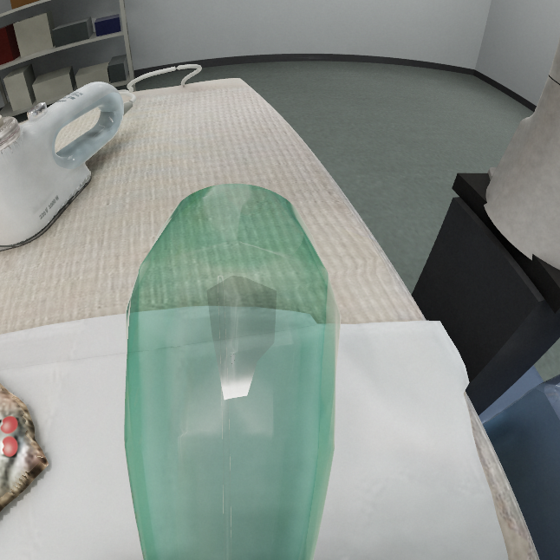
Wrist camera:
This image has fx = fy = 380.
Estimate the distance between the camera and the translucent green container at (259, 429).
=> 106 millimetres.
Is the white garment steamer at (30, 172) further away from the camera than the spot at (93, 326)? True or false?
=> True.
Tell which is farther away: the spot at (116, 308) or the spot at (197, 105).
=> The spot at (197, 105).
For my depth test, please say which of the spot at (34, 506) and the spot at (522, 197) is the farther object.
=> The spot at (522, 197).
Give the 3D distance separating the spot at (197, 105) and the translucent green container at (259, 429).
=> 481 millimetres.
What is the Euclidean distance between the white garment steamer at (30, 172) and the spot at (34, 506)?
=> 252 millimetres.
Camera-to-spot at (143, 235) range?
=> 285 millimetres.
